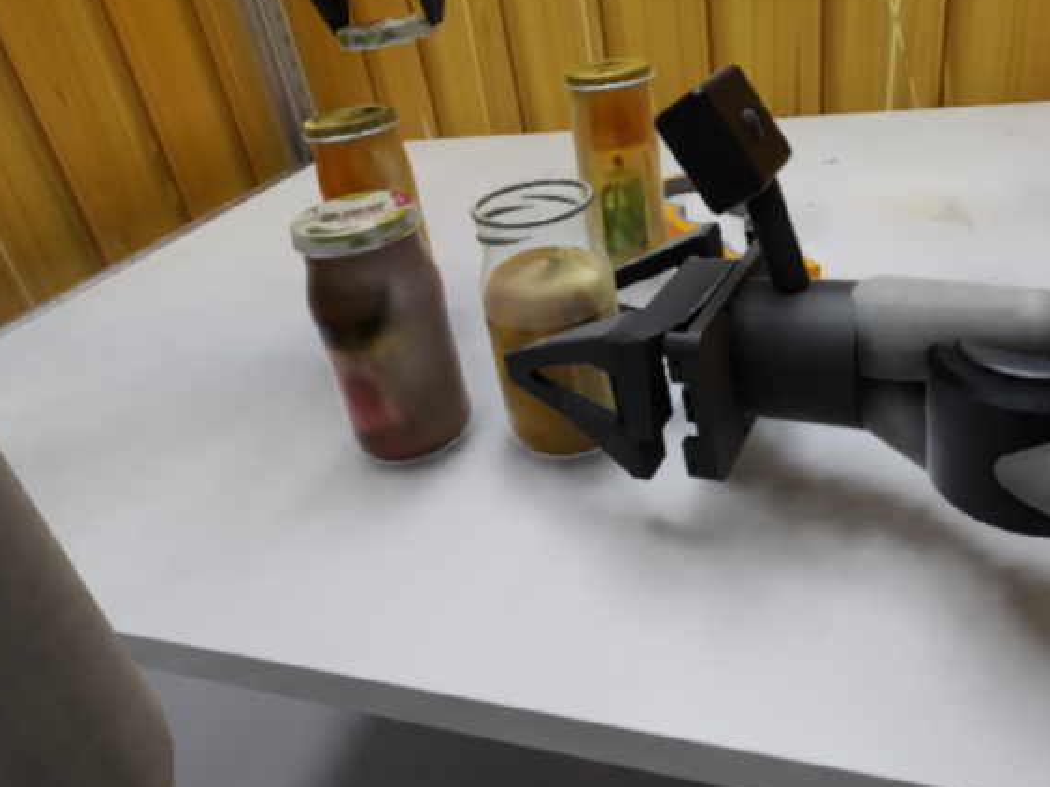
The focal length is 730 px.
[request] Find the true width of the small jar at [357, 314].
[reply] 6.1cm
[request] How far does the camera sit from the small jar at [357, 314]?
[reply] 32.0cm
